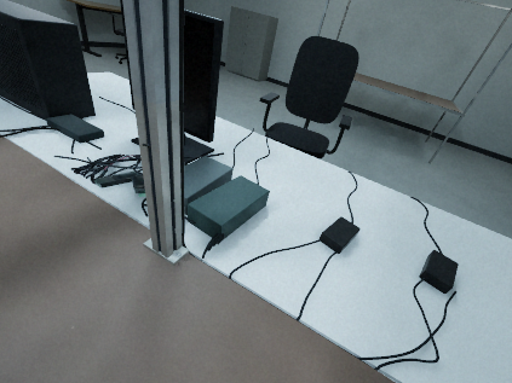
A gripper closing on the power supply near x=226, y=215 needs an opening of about 111 millimeters.
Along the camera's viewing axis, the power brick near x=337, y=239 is 594 millimeters out.
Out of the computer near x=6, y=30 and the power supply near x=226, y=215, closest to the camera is the power supply.
